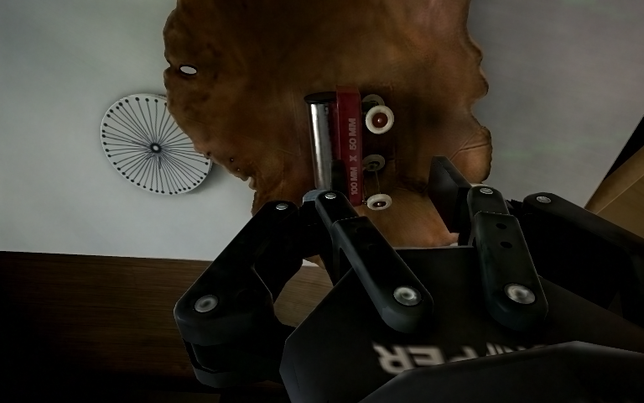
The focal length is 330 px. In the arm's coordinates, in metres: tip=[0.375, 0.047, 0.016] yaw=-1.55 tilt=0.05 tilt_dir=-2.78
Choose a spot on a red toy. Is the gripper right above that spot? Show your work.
Red toy: pixel (373, 111)
Going straight down, the gripper lands at: (365, 118)
Offset right in the picture ≈ 0.005 m
Offset up in the picture ≈ 0.007 m
Picture right, in the arm's axes = (cos(yaw), sin(yaw)) = (cos(-1.55), sin(-1.55)) = (0.021, -1.000)
Picture up, in the arm's axes = (-sin(yaw), cos(yaw)) = (1.000, 0.021)
Move = offset right × picture right + offset up × picture up = 0.005 × (0.021, -1.000) + 0.007 × (1.000, 0.021) = (0.007, -0.005) m
Target = tip + move = (0.375, 0.047) + (0.007, -0.005) = (0.382, 0.042) m
Distance to move = √(0.007² + (-0.005)²) = 0.009 m
Lined up (within 0.02 m)? 0.009 < 0.02, so yes
